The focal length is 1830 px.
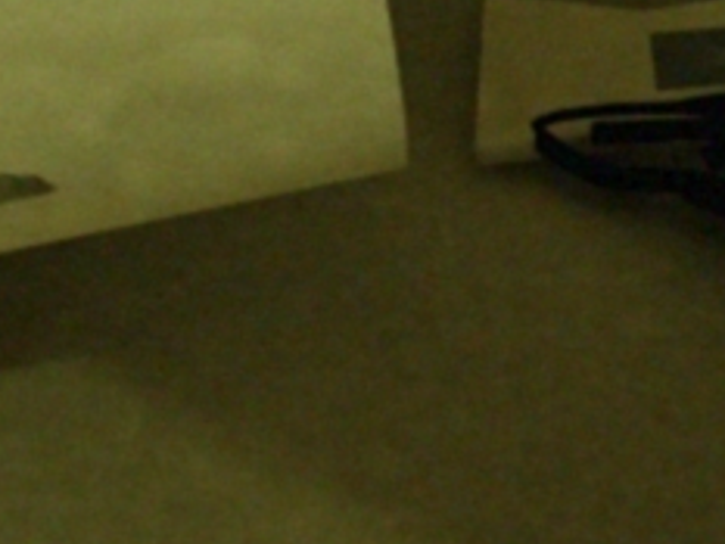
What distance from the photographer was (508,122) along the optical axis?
1.532 feet

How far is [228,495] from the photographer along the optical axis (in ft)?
1.20

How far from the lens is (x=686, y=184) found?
0.44m

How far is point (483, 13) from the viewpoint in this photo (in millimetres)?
522

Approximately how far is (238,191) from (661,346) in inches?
4.00

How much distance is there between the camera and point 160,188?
36.2 cm

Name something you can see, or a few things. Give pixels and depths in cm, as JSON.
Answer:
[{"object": "flat beige rectangle", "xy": [620, 66], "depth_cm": 49.1}]

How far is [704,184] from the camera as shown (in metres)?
0.43

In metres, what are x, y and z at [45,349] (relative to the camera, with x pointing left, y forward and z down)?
(0.069, 0.405, 0.017)

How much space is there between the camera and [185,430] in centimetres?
38.1

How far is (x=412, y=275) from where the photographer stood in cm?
42.7

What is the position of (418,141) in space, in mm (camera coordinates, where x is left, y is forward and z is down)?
(-15, 477, -34)

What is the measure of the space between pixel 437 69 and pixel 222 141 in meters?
0.17
